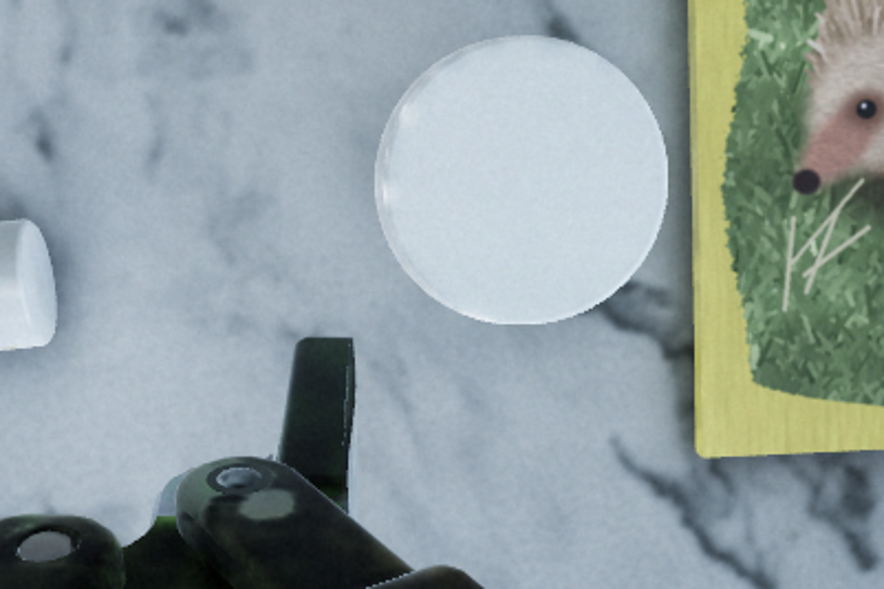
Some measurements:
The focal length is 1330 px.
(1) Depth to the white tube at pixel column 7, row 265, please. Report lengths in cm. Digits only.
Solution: 28.7
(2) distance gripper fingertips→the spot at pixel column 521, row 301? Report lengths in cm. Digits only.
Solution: 5.2
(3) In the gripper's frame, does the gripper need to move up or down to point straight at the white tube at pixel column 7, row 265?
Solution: down
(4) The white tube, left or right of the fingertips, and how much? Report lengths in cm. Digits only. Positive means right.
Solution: -11.2
